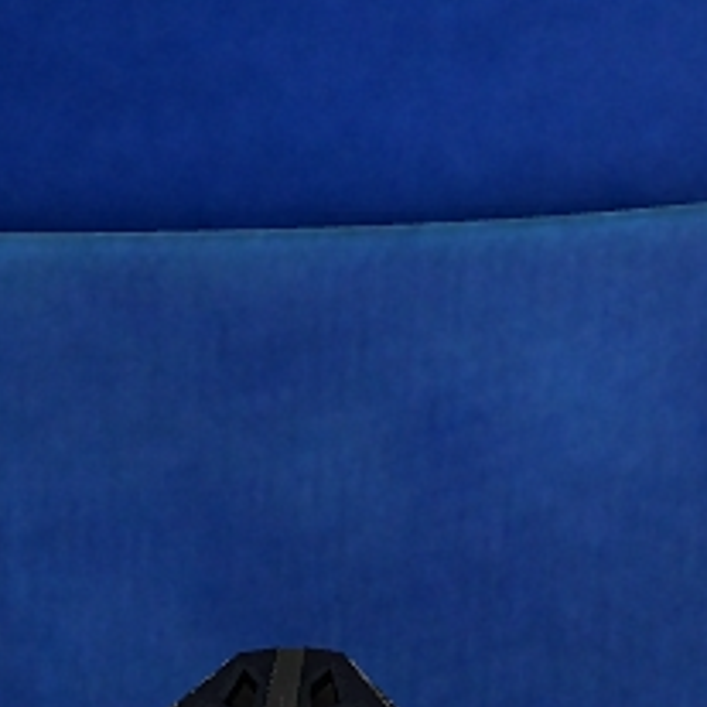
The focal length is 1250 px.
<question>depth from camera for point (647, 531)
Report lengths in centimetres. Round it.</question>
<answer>about 15 centimetres</answer>
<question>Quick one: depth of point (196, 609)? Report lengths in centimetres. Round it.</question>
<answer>about 16 centimetres</answer>
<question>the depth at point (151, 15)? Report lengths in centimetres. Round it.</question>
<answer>about 15 centimetres</answer>
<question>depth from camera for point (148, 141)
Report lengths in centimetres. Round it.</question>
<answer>about 15 centimetres</answer>
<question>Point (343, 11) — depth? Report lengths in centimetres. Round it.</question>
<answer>about 15 centimetres</answer>
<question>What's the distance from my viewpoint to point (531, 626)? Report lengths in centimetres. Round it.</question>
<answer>about 15 centimetres</answer>
